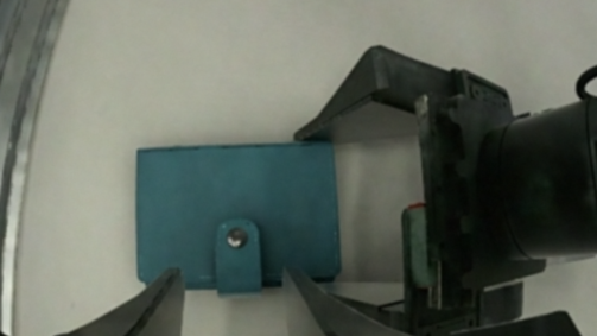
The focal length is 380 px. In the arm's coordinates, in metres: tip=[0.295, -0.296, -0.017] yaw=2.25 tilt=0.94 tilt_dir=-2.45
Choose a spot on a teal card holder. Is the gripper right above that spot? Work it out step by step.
Teal card holder: pixel (240, 191)
Spot straight below the gripper: (233, 261)
Error right in the picture ≈ 0.003 m
Error up in the picture ≈ 0.035 m
Picture right, in the arm's axes = (cos(yaw), sin(yaw)) = (cos(2.25), sin(2.25)) = (-0.628, 0.778)
Picture up, in the arm's axes = (-sin(yaw), cos(yaw)) = (-0.778, -0.628)
Move = error right × picture right + error up × picture up = 0.003 × (-0.628, 0.778) + 0.035 × (-0.778, -0.628) = (-0.029, -0.020) m
Goal = tip + move = (0.295, -0.296) + (-0.029, -0.020) = (0.266, -0.316) m
Length of the move = √((-0.029)² + (-0.020)²) = 0.035 m
Lined up (within 0.02 m)? 0.035 ≥ 0.02, so no
